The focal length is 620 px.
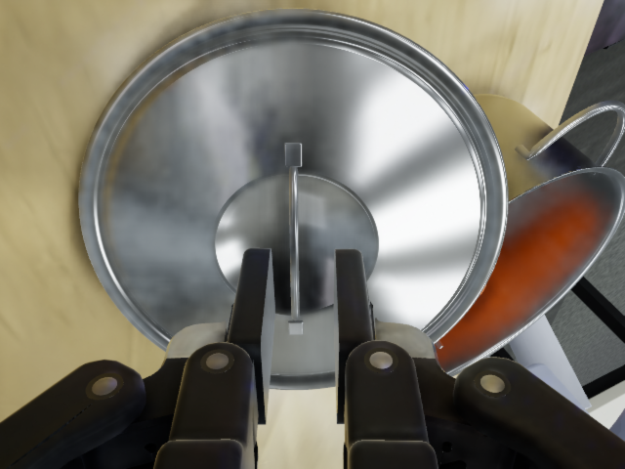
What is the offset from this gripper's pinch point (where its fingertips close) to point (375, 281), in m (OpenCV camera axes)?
(0.020, 0.002, 0.020)

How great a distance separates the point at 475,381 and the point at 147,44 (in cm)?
11.0

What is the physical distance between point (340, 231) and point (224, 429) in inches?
3.30

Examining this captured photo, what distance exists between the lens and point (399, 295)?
0.179 metres

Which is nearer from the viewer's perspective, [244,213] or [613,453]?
[613,453]

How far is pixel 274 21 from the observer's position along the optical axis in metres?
0.147

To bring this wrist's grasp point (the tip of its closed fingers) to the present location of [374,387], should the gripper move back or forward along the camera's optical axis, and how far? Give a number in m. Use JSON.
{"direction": "back", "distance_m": 0.051}

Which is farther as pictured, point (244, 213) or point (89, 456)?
point (244, 213)

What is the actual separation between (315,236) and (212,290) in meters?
0.033

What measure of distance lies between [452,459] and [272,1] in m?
0.120

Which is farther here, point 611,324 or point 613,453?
point 611,324

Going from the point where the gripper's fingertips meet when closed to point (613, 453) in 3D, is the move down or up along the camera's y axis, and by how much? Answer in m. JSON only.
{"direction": "down", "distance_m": 0.020}

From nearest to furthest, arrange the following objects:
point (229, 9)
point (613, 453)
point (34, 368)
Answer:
point (613, 453) < point (229, 9) < point (34, 368)

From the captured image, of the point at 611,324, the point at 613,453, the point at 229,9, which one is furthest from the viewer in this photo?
the point at 611,324

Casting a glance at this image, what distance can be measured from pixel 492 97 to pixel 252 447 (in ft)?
0.551

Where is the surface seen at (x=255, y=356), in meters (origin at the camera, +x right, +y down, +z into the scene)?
(-0.011, 0.023, 0.117)

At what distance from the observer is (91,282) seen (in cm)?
20.0

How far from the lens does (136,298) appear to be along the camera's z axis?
0.608ft

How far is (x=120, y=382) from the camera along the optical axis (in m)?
0.103

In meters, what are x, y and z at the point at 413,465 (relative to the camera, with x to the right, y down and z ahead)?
(0.014, 0.031, 0.083)

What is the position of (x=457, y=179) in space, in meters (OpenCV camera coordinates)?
(0.039, -0.015, 0.166)

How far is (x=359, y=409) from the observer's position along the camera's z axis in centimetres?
9.8

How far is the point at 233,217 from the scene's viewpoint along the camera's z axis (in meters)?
0.164

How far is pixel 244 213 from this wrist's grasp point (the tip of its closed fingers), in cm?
2.6

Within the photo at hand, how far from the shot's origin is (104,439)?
9.8 cm

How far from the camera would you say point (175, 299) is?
18.1 centimetres

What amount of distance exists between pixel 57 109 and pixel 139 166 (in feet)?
0.078
